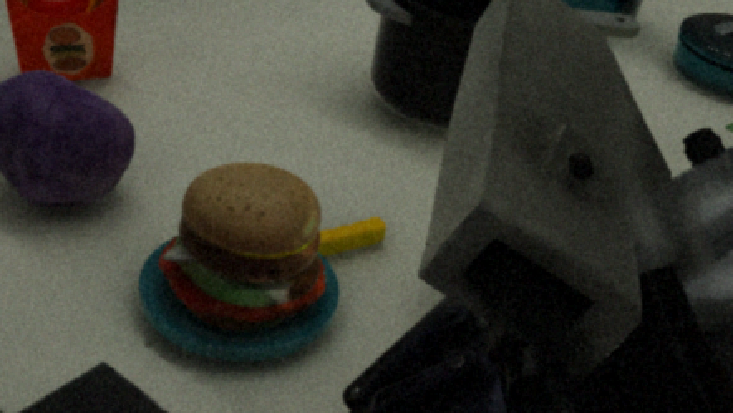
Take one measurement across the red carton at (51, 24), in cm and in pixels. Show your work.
True size ≈ 6.8 cm
Edges: (10, 26), (115, 23)
Size in pixels = sqrt((115 - 10)^2 + (26 - 23)^2) = 105 px
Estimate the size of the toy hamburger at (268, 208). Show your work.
True size ≈ 6.3 cm
Edges: (182, 208), (320, 208)
Size in pixels = 320 - 182 = 138 px
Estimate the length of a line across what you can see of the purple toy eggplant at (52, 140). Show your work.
True size ≈ 6.7 cm
Edges: (22, 197), (81, 87)
Size in pixels = sqrt((81 - 22)^2 + (197 - 87)^2) = 125 px
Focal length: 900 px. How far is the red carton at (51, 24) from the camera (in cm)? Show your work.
Depth = focal length * true size / size in pixels = 900 * 6.8 / 105 = 58.3 cm
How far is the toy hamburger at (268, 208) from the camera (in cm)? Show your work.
Depth = focal length * true size / size in pixels = 900 * 6.3 / 138 = 41.1 cm
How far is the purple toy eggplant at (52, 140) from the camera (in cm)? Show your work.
Depth = focal length * true size / size in pixels = 900 * 6.7 / 125 = 48.2 cm
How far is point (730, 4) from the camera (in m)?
0.901
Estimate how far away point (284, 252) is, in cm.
40.2
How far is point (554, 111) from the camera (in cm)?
19.7
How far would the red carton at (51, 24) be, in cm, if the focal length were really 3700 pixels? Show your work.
Depth = focal length * true size / size in pixels = 3700 * 6.8 / 105 = 239.6 cm
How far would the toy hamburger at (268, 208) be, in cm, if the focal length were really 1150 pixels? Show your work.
Depth = focal length * true size / size in pixels = 1150 * 6.3 / 138 = 52.5 cm
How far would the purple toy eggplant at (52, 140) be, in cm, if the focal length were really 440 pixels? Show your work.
Depth = focal length * true size / size in pixels = 440 * 6.7 / 125 = 23.6 cm
